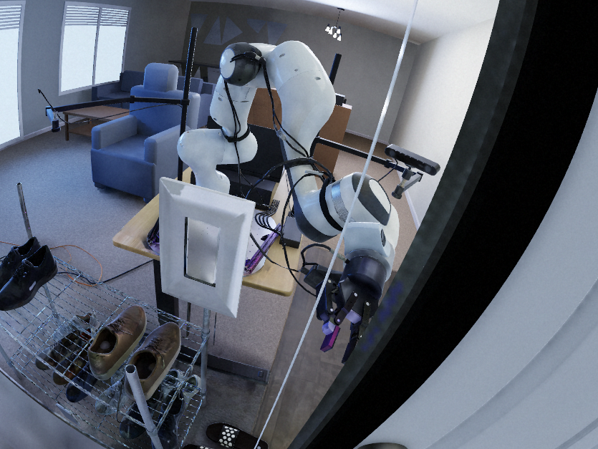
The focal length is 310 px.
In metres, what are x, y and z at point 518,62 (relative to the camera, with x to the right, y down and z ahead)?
(0.106, -0.078, 0.110)

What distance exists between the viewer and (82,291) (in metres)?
1.56

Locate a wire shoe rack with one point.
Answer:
[137,392]

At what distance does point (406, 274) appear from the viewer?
199mm

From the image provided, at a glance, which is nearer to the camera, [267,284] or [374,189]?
[374,189]

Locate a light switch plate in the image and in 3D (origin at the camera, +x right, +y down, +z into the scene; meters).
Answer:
(193, 236), at (-0.089, 0.010, 0.251)

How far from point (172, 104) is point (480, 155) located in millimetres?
1358

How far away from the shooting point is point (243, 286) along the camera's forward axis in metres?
2.00

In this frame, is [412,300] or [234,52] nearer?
[412,300]

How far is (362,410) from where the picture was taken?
212 mm

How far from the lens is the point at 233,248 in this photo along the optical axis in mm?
244

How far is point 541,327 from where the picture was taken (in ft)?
0.56

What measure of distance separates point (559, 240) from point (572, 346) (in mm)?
124

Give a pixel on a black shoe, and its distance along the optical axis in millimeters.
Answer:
(24, 288), 768 millimeters

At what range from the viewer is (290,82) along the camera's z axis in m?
0.56

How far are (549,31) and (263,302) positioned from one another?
6.397 ft

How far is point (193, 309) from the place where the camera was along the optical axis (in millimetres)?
1721

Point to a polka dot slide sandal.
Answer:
(229, 439)

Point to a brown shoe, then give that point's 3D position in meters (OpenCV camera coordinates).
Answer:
(108, 344), at (-0.558, 0.351, 0.749)

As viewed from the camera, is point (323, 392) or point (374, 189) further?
point (323, 392)

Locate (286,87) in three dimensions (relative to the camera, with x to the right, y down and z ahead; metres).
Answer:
(-0.024, -0.266, 0.563)

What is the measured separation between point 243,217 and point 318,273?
0.36 m
